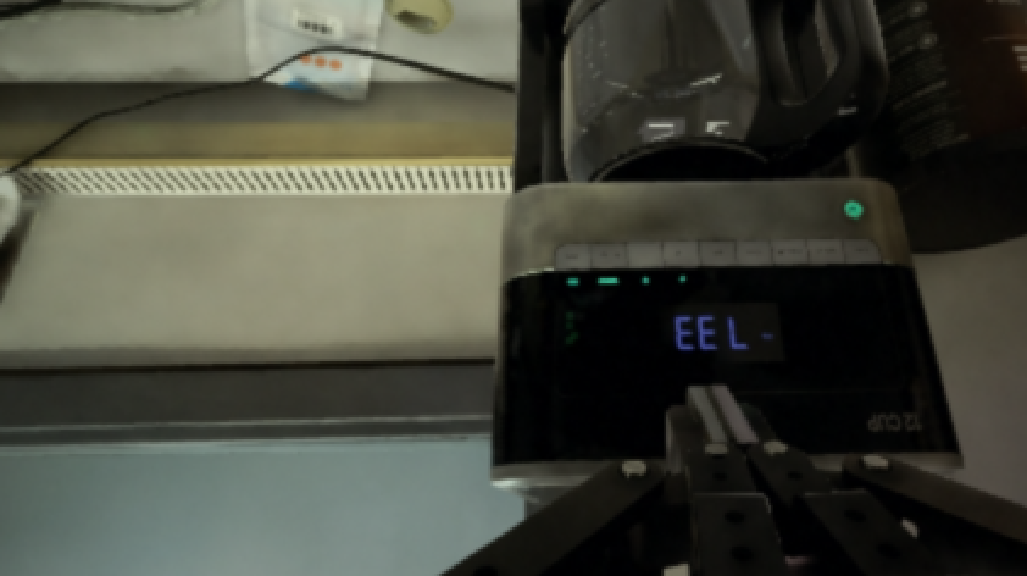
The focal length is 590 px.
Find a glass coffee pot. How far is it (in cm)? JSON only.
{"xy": [647, 45], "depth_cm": 32.5}
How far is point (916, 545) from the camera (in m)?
0.087
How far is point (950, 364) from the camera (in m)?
0.518
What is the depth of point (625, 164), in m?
0.325
